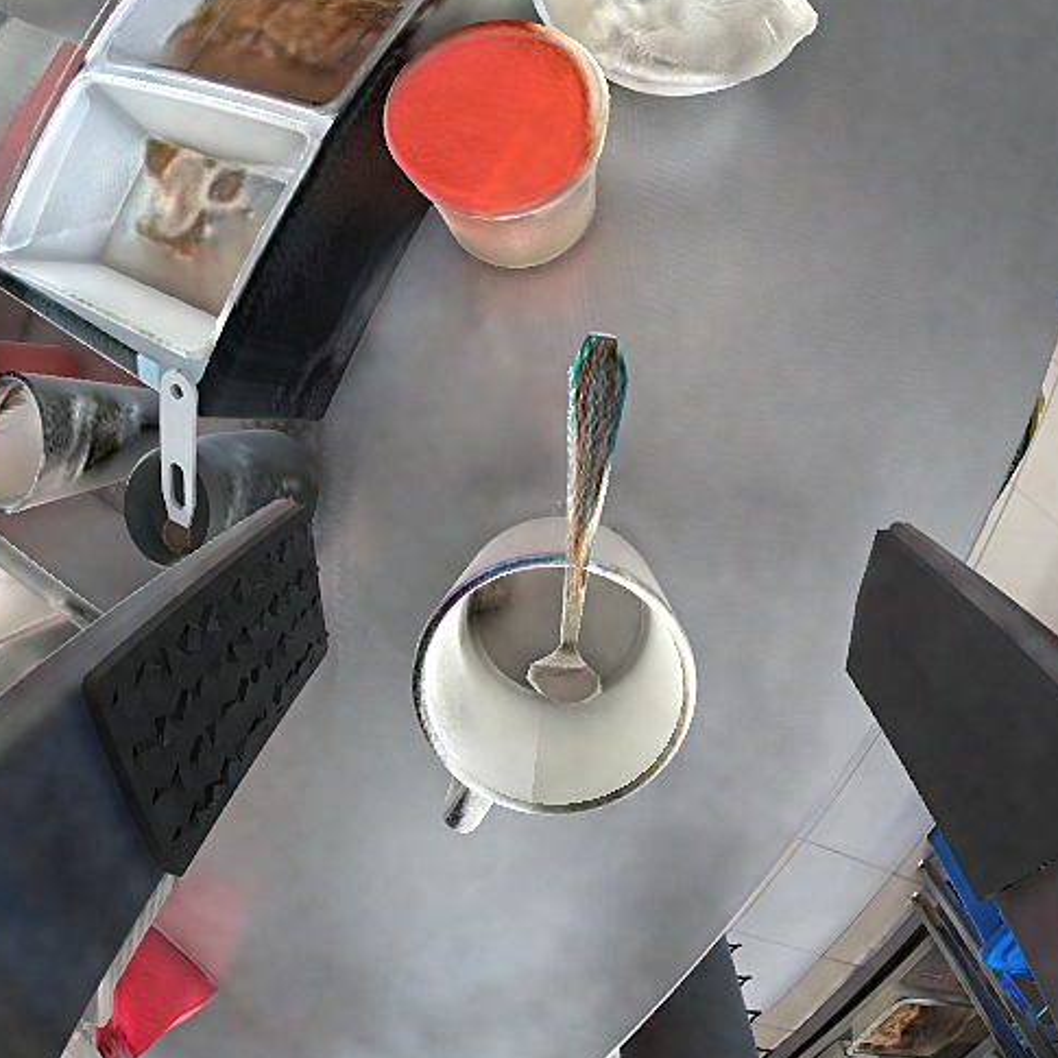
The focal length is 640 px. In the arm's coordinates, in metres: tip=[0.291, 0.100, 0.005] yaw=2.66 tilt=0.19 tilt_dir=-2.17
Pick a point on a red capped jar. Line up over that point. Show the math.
Red capped jar: at (502, 99)
Going straight down, the gripper lands at: (583, 522)
Offset right in the image ≈ -0.026 m
Offset up in the image ≈ 0.126 m
Image right, in the arm's axes = (cos(yaw), sin(yaw)) = (cos(2.66), sin(2.66)) = (-0.886, 0.463)
Image up, in the arm's axes = (-sin(yaw), cos(yaw)) = (-0.463, -0.886)
Move = offset right · image right + offset up · image up = -0.026 · (-0.886, 0.463) + 0.126 · (-0.463, -0.886) = (-0.035, -0.124) m
New position = tip + move = (0.291, 0.100) + (-0.035, -0.124) = (0.256, -0.024) m
Length of the move = √((-0.035)² + (-0.124)²) = 0.129 m
Lined up before moving (within 0.02 m)? 0.129 ≥ 0.02, so no
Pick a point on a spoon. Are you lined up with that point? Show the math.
Spoon: at (596, 391)
Going straight down, the gripper lands at: (583, 522)
Offset right in the image ≈ 0.001 m
Offset up in the image ≈ 0.031 m
Image right, in the arm's axes = (cos(yaw), sin(yaw)) = (cos(2.66), sin(2.66)) = (-0.886, 0.463)
Image up, in the arm's axes = (-sin(yaw), cos(yaw)) = (-0.463, -0.886)
Move = offset right · image right + offset up · image up = 0.001 · (-0.886, 0.463) + 0.031 · (-0.463, -0.886) = (-0.015, -0.027) m
New position = tip + move = (0.291, 0.100) + (-0.015, -0.027) = (0.276, 0.073) m
Length of the move = √((-0.015)² + (-0.027)²) = 0.031 m
Lined up (within 0.02 m)? 0.031 ≥ 0.02, so no
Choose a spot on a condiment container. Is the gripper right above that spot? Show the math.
Condiment container: at (169, 197)
Going straight down, the gripper lands at: (583, 522)
Offset right in the image ≈ -0.183 m
Offset up in the image ≈ 0.134 m
Image right, in the arm's axes = (cos(yaw), sin(yaw)) = (cos(2.66), sin(2.66)) = (-0.886, 0.463)
Image up, in the arm's axes = (-sin(yaw), cos(yaw)) = (-0.463, -0.886)
Move = offset right · image right + offset up · image up = -0.183 · (-0.886, 0.463) + 0.134 · (-0.463, -0.886) = (0.100, -0.203) m
New position = tip + move = (0.291, 0.100) + (0.100, -0.203) = (0.391, -0.103) m
Length of the move = √(0.100² + (-0.203)²) = 0.226 m
Lined up (within 0.02 m)? 0.226 ≥ 0.02, so no
